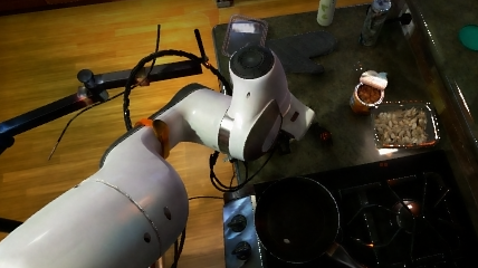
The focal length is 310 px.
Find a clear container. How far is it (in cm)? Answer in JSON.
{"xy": [433, 123], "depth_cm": 86.4}
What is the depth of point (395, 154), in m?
0.900
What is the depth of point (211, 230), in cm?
171.4
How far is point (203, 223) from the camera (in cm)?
172.4
